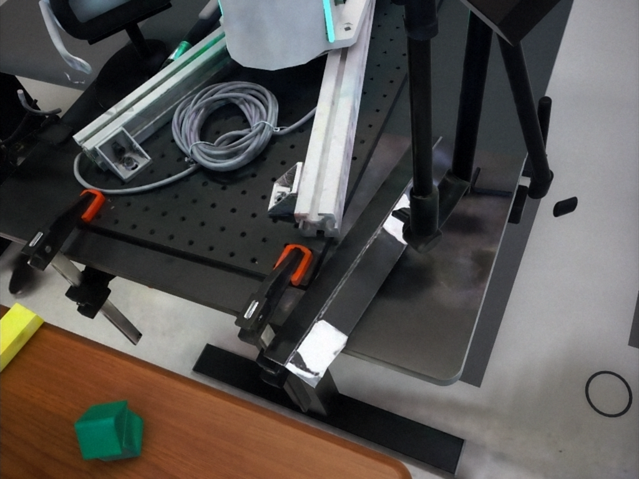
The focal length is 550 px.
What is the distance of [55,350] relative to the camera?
19.38 inches

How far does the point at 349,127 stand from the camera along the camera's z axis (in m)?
0.580

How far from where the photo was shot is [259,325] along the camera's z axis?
0.486m

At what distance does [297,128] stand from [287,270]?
20.5 centimetres

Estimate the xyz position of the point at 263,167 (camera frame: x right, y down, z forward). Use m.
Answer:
(-0.064, -0.081, 0.619)

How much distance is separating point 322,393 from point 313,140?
2.039 ft

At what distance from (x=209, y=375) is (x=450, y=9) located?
89.6cm

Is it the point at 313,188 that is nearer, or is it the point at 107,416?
the point at 107,416

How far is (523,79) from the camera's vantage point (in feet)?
1.377

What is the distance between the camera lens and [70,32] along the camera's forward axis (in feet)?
2.214

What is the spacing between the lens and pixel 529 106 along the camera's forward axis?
1.459 feet

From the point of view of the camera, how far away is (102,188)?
25.41 inches

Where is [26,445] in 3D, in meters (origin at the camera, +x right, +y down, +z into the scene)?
(-0.238, 0.167, 0.445)

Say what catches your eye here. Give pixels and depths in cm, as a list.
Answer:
- green block (93,431): 39.4 cm
- coiled grey cable (266,125): 62.4 cm

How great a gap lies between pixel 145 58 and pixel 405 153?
0.427 m

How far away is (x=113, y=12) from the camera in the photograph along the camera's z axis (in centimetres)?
69.6

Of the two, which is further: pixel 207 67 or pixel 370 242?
pixel 207 67
